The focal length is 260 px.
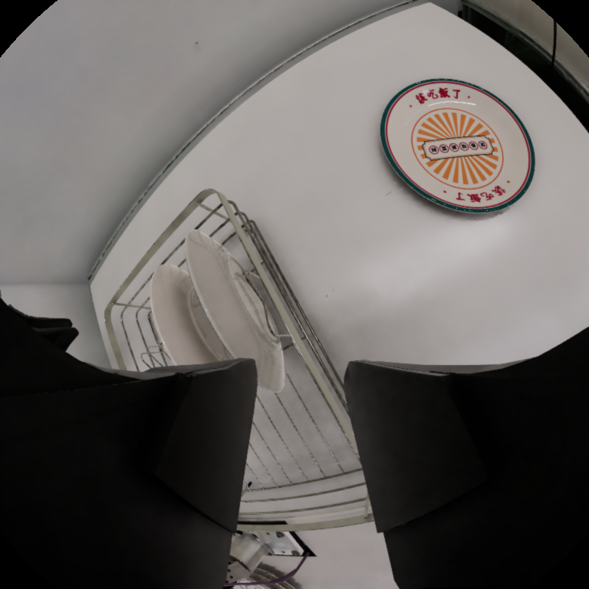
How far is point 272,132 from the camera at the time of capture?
0.356m

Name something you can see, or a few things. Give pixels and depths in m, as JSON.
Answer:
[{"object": "silver wire dish rack", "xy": [147, 256], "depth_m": 0.309}, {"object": "teal rimmed plate", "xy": [482, 160], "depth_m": 0.235}]

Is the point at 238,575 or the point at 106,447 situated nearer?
the point at 106,447

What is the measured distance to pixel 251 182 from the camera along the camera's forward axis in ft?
1.213

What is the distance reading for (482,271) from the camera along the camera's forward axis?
9.76 inches

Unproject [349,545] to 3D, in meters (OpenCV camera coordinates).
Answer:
(0.098, 0.450, 0.305)

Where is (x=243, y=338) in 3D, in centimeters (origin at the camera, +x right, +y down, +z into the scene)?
(-3.8, 3.2, 18.7)

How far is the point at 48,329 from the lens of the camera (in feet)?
0.894

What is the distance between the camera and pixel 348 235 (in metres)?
0.313

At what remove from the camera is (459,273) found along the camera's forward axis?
26.0 cm

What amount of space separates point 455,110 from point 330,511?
0.628m

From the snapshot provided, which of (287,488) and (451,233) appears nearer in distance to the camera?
(451,233)

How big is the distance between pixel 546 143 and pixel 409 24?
31.2 cm

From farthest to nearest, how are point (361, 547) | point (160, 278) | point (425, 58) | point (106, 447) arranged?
point (361, 547) > point (425, 58) > point (160, 278) > point (106, 447)

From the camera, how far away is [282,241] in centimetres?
35.0

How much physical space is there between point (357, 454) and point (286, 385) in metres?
0.168

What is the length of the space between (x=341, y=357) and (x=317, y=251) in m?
0.138

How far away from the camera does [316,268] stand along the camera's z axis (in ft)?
1.085
